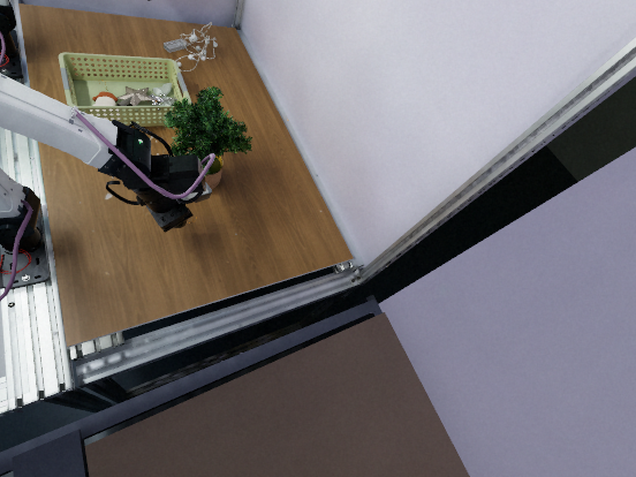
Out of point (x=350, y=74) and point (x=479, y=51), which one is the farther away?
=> point (x=350, y=74)
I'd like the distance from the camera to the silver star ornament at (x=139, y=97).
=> 37.0 inches
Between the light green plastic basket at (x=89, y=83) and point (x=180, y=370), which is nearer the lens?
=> the light green plastic basket at (x=89, y=83)
